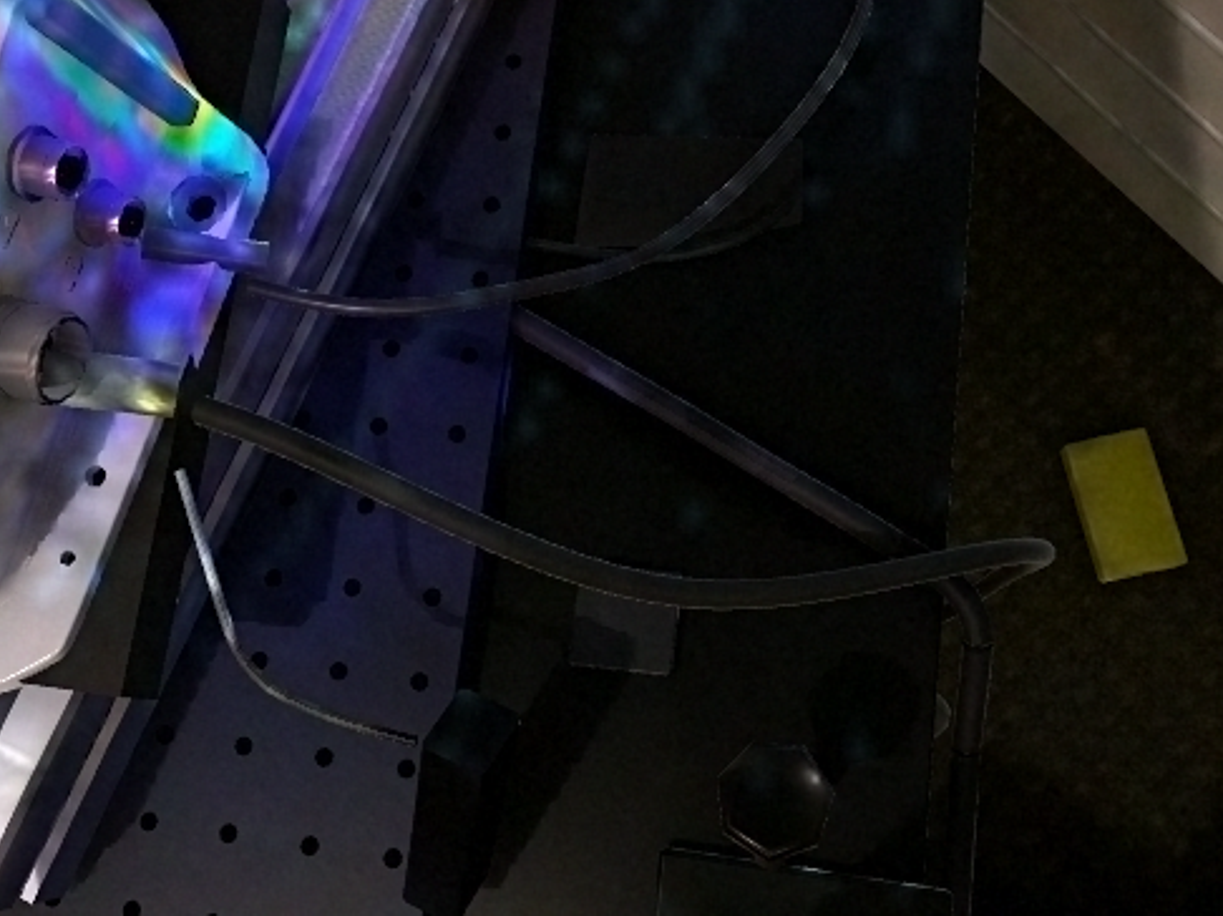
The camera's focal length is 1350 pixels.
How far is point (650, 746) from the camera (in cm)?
40.1
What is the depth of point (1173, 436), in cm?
112.3
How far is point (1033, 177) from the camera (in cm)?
119.2
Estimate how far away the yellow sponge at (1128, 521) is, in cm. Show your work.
Actual size: about 11.6 cm
Edge pixels: (1102, 435), (1144, 573)
Apparent size = sqrt((1144 - 1102)^2 + (573 - 435)^2) = 144 px
Depth = focal length * actual size / apparent size = 1350 * 11.6 / 144 = 108.8 cm
